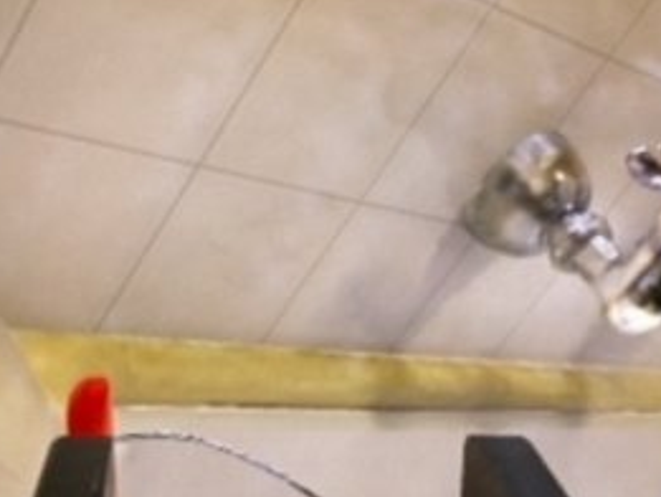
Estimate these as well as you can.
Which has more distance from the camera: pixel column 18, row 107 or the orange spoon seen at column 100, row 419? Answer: Pixel column 18, row 107.
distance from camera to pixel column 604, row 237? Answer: Approximately 0.622 m.
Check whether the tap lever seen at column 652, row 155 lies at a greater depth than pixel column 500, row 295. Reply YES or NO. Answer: NO.
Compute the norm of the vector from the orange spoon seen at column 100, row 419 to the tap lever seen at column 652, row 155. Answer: Approximately 0.401 m.
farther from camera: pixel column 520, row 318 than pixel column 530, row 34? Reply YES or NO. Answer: YES.
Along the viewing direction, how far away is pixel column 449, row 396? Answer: Approximately 0.724 m.
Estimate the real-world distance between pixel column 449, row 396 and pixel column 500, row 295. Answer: Approximately 0.067 m.
